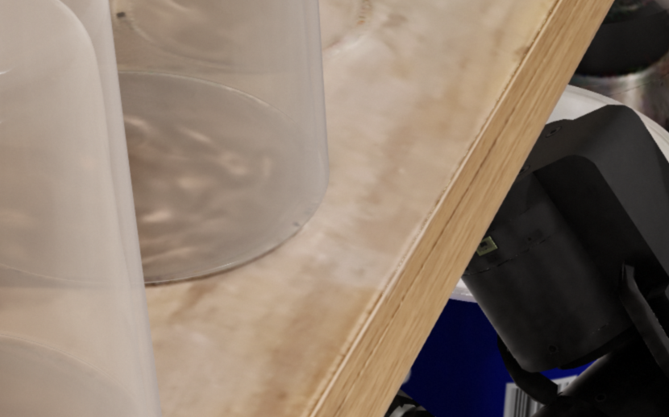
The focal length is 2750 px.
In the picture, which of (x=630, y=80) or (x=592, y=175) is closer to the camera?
(x=592, y=175)

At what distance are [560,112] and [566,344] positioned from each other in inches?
23.97

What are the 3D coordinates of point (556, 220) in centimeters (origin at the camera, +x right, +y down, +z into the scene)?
(6.8, 0.4, 83.6)

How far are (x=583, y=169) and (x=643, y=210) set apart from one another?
2.4 centimetres

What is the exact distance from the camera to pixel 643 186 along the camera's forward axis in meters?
0.84

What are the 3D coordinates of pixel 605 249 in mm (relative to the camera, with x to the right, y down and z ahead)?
(82, 12, 835)

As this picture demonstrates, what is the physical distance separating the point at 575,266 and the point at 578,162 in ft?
0.11

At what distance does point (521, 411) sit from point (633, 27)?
1.039 feet

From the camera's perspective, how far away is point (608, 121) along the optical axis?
2.759 feet

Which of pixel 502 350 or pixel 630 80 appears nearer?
pixel 502 350

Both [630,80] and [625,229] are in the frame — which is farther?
[630,80]

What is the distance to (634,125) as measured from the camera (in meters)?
0.85

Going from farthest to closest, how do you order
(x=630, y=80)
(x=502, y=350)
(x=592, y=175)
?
(x=630, y=80) > (x=502, y=350) > (x=592, y=175)

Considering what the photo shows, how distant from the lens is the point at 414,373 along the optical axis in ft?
4.39

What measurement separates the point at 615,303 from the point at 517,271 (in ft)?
0.10

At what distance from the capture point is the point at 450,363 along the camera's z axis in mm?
1327

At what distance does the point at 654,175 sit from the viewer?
84.4 cm

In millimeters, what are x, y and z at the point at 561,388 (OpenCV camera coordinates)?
(110, 88, 1338)

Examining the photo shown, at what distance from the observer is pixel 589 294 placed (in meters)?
0.84

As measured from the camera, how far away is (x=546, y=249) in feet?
2.75

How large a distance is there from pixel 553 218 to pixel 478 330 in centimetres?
47.8

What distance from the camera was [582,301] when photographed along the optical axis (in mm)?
841

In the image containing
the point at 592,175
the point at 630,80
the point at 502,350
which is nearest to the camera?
the point at 592,175
